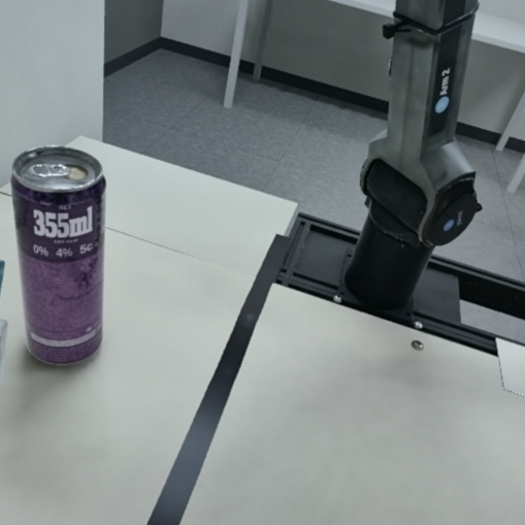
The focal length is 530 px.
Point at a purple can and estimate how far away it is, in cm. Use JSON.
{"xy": [47, 215], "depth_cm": 31.5}
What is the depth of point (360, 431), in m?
0.406
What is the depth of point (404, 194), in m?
0.466
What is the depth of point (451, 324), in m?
0.541
